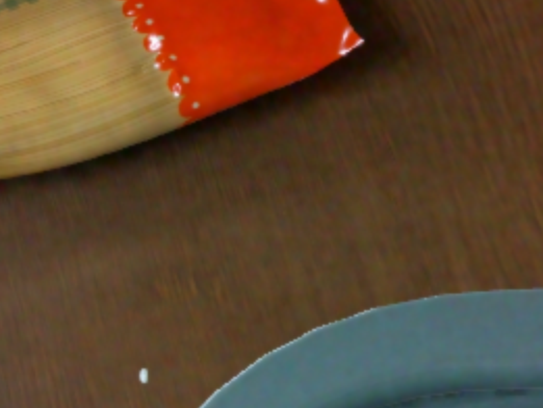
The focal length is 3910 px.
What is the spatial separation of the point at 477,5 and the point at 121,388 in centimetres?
18.5

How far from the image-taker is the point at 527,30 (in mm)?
1142

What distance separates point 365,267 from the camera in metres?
1.07

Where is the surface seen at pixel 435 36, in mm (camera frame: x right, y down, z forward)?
(48, -49, 1140)

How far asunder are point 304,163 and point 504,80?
6.7cm

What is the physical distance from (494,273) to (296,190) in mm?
64

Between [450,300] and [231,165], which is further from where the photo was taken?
[231,165]

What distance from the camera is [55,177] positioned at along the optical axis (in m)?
1.10

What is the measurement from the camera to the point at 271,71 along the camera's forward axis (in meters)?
1.09

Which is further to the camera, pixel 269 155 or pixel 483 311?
pixel 269 155

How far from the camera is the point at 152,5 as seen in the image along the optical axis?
109.9cm

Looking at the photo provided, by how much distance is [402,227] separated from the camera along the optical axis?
1.08 metres

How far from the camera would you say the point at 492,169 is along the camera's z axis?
1.10 meters

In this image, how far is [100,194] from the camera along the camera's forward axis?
1093 mm

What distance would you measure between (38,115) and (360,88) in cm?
10.5

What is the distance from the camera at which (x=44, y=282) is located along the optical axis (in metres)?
1.07

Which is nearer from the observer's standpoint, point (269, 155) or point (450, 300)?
point (450, 300)

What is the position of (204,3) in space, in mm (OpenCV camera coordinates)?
(-19, -57, 1100)

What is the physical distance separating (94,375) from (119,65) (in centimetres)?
9.5

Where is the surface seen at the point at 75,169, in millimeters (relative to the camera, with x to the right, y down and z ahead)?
(-55, -10, 1101)

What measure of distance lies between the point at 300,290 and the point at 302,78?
0.211ft
